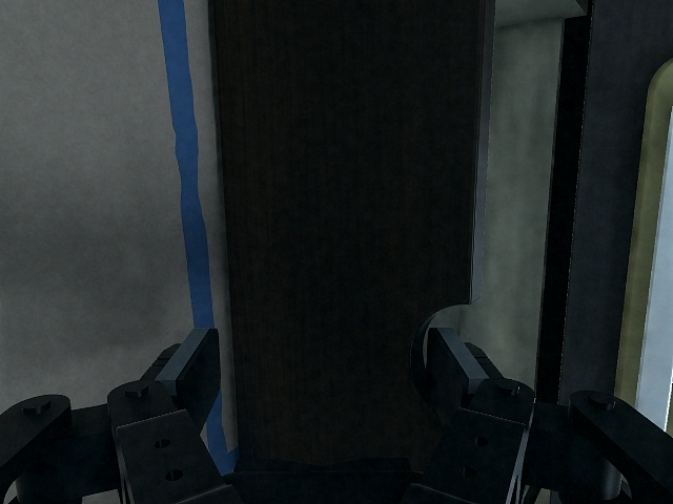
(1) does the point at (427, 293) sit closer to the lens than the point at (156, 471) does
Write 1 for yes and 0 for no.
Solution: 0
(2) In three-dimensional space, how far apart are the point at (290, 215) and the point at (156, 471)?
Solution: 110 mm
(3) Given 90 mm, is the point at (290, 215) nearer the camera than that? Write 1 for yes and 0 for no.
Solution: 0
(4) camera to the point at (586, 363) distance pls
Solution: 242 mm
